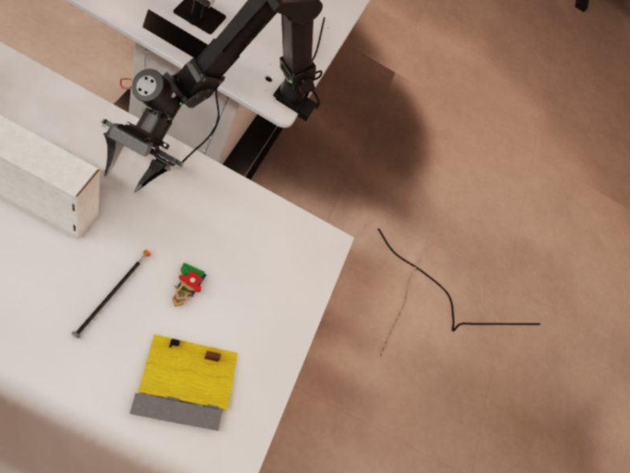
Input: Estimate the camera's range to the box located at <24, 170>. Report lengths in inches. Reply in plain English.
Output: It's roughly 34.5 in from the lens.
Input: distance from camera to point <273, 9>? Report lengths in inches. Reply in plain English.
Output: It's roughly 35.9 in from the lens.
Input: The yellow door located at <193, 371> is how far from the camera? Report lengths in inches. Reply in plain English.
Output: Depth: 38.6 in.
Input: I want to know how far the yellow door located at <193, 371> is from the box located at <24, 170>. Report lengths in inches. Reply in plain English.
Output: Estimated: 17.3 in.
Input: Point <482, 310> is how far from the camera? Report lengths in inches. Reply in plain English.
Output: Its depth is about 87.2 in.
